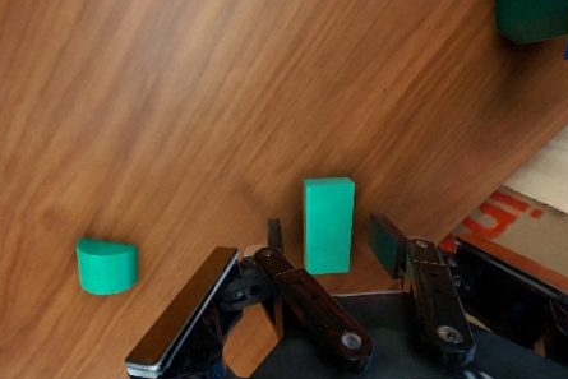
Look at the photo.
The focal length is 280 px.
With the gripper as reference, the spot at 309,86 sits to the left.
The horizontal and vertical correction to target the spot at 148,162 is 10 cm left and 4 cm up.
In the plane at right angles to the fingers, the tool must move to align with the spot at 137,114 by 11 cm left and 7 cm up.
